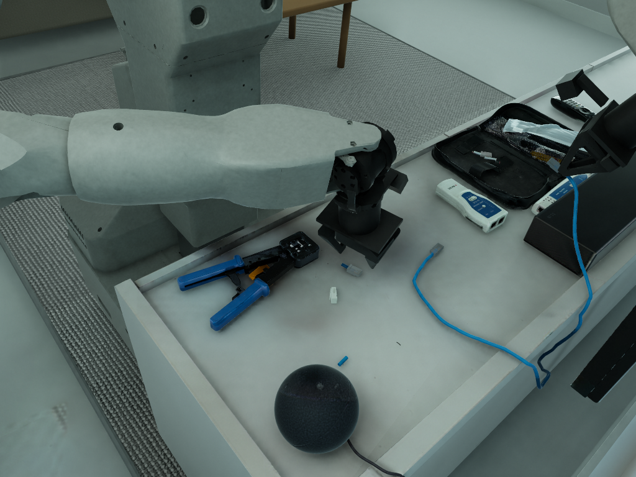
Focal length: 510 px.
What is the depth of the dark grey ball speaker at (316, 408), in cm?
57.7
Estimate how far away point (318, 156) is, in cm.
54.8
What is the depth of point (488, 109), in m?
2.39
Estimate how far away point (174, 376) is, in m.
0.65
